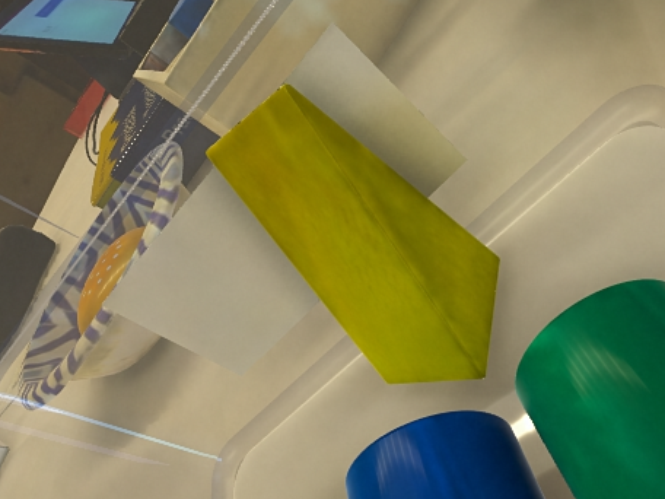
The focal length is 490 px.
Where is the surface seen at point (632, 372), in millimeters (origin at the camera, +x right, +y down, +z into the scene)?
(34, 14, 50)

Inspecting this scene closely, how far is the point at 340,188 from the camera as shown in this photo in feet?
0.275

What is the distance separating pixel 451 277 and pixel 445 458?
1.50 inches

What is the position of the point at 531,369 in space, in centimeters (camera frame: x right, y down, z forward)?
(2.7, 1.6, 6.2)

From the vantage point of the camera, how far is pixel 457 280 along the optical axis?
93 millimetres

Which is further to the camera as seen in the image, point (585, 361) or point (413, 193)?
point (413, 193)

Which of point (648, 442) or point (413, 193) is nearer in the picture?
point (648, 442)

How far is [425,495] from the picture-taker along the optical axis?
0.197 feet

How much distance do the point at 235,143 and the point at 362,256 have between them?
0.030 metres

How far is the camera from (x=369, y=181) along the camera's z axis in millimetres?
85

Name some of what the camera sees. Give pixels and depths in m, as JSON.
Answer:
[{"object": "yellow toy", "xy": [391, 286], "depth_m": 0.091}]

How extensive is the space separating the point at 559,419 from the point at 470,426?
1.4 cm

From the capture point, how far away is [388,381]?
0.368ft

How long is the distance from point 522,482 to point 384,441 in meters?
0.020

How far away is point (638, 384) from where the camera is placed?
49 mm

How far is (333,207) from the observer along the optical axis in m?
0.088

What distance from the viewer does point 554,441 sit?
5.7 centimetres
